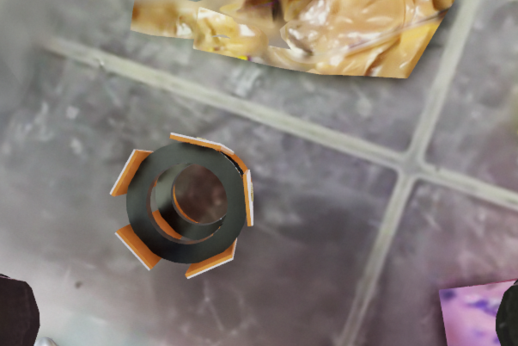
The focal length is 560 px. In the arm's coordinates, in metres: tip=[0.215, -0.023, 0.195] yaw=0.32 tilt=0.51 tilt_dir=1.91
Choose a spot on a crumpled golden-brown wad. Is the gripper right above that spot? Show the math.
Crumpled golden-brown wad: pixel (376, 10)
Spot straight below the gripper: (256, 204)
Gap right in the image ≈ 0.050 m
Gap up in the image ≈ 0.082 m
Image right, in the arm's axes = (cos(yaw), sin(yaw)) = (cos(0.32), sin(0.32)) = (0.949, 0.315)
Image up, in the arm's axes = (-sin(yaw), cos(yaw)) = (-0.315, 0.949)
Move = gap right × image right + gap up × image up = 0.050 × (0.949, 0.315) + 0.082 × (-0.315, 0.949) = (0.022, 0.094) m
Target = tip + move = (0.215, -0.023) + (0.022, 0.094) = (0.237, 0.071) m
Length of the move = √(0.022² + 0.094²) = 0.097 m
Lined up (within 0.02 m)? 0.097 ≥ 0.02, so no
